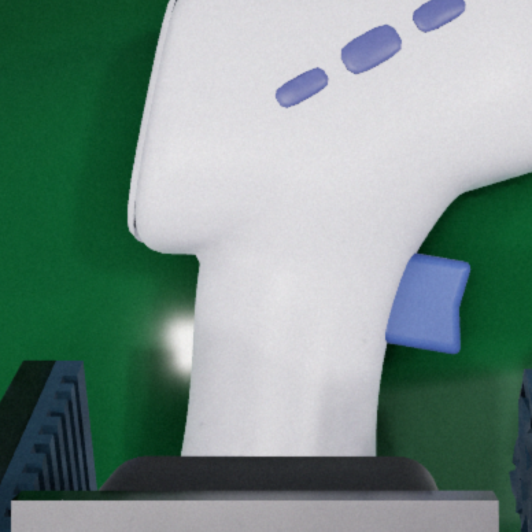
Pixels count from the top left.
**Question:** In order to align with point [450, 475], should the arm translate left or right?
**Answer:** Point [450, 475]? right.

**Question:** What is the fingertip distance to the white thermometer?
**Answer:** I'd put it at 51 millimeters.

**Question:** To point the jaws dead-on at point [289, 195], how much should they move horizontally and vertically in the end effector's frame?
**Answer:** It's 2 millimeters left and 25 millimeters up in the gripper's frame.

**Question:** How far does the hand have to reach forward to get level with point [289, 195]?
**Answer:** 32 millimeters forward.

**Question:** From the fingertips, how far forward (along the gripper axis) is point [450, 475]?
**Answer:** Around 37 millimeters forward.

